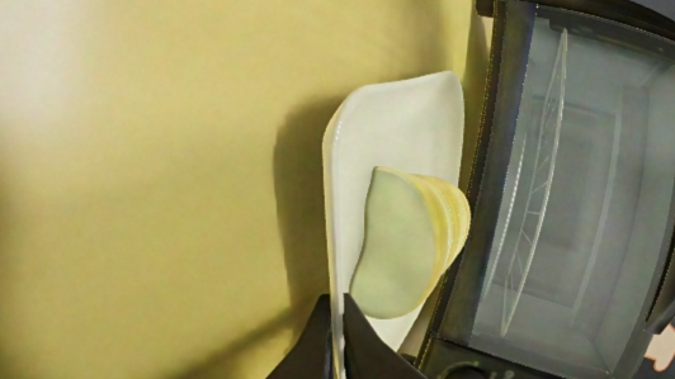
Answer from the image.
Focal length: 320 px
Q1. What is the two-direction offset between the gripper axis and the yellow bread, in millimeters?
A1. Right 22 mm; up 23 mm

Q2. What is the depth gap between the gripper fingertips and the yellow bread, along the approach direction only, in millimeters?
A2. 11 mm

